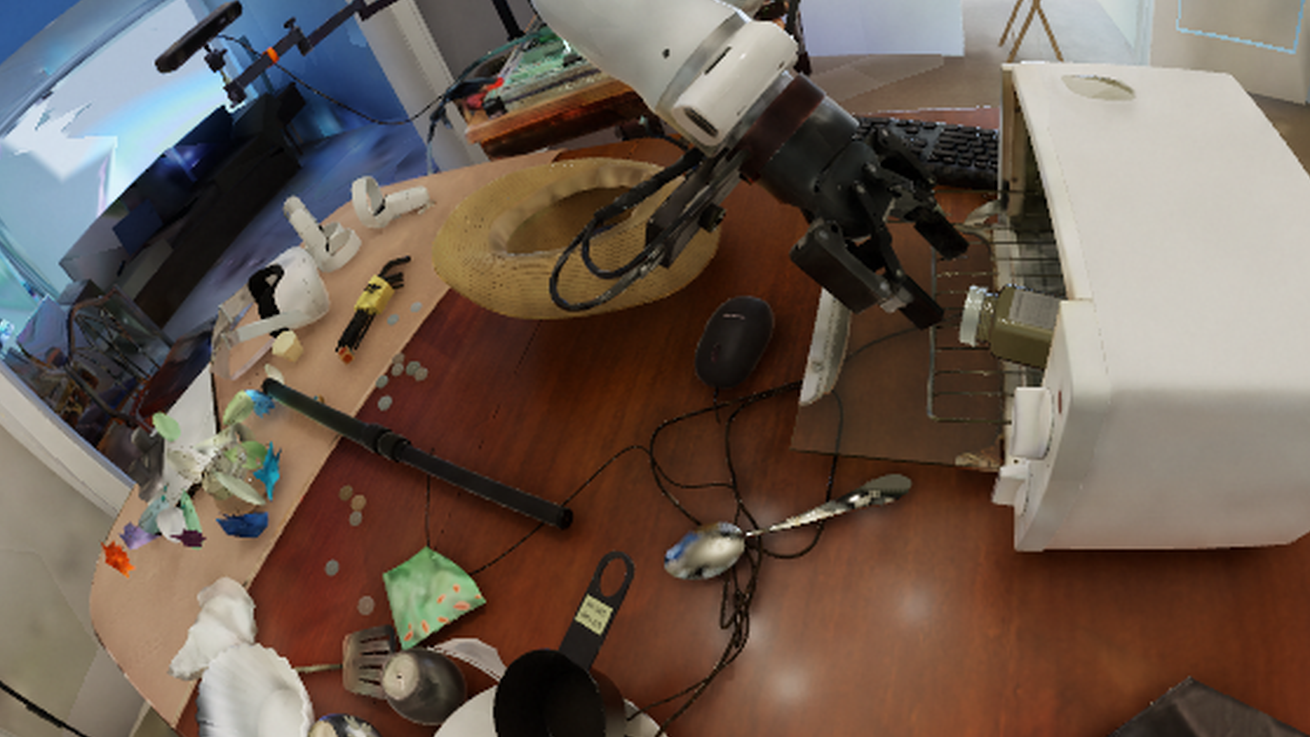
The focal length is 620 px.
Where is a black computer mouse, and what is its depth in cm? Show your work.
Position in the image: (735, 355)
Edge pixels: (701, 338), (753, 369)
Span in pixels = sqrt((753 - 701)^2 + (369 - 338)^2) = 61 px
Actual span: about 5.5 cm
Depth = focal length * actual span / span in pixels = 620 * 5.5 / 61 = 55.9 cm
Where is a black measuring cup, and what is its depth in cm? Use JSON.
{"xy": [566, 733], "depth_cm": 35.1}
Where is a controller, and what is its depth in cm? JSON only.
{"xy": [381, 217], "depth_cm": 98.8}
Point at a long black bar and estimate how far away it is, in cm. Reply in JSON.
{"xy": [367, 440], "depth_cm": 58.9}
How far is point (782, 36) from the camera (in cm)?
28.3
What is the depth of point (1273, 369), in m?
0.204
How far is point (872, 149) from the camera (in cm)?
40.5
